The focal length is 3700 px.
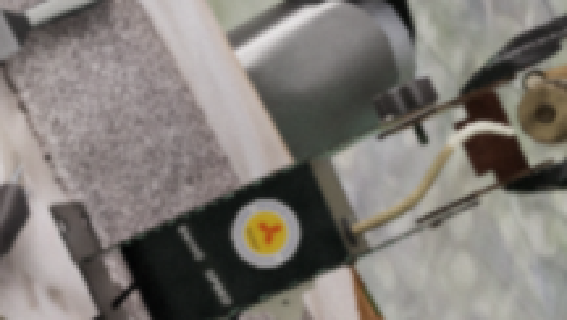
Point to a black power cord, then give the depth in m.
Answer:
(1, 242), 1.787 m

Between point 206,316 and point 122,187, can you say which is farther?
point 122,187

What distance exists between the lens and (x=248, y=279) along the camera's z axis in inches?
68.80

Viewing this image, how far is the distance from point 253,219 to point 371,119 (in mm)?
484

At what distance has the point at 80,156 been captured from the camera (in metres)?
1.902

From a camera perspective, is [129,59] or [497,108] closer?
[497,108]

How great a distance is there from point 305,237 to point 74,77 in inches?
9.25

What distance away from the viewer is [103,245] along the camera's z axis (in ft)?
6.181

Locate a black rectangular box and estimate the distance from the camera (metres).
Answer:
[266, 234], 1.747 metres

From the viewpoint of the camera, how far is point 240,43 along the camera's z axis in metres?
2.214

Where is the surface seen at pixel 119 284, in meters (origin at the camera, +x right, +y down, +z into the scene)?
(-0.083, 0.063, 1.882)

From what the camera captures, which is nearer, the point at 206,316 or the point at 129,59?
the point at 206,316

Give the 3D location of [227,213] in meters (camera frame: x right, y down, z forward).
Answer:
(-0.027, 0.025, 1.748)

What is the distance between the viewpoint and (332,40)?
221.4cm

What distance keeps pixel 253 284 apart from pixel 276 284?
0.011 metres

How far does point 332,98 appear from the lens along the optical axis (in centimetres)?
221.3

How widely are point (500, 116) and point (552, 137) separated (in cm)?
4.4

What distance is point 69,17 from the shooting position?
194.1 centimetres

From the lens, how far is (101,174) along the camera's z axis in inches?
75.26
